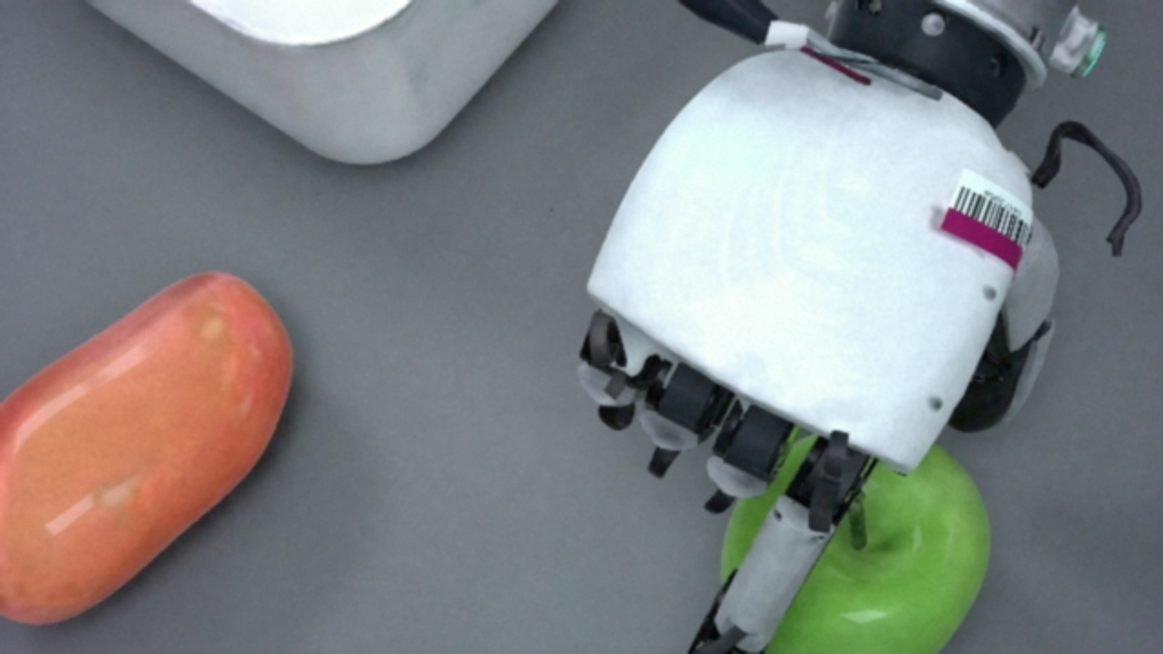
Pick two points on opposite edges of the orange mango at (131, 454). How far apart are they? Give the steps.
Actual size ≈ 6.5 cm
Opposite edges: (52, 363), (191, 524)
Apparent size = √((191 − 52)² + (524 − 363)²) = 213 px
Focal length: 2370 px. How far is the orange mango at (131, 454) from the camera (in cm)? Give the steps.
Distance = focal length × actual size ÷ apparent size = 2370 × 6.5 ÷ 213 = 72.3 cm
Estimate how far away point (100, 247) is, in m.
0.809
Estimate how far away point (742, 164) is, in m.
0.570
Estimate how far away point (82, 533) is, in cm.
70.4
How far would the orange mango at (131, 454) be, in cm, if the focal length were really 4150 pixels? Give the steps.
Distance = focal length × actual size ÷ apparent size = 4150 × 6.5 ÷ 213 = 126.6 cm
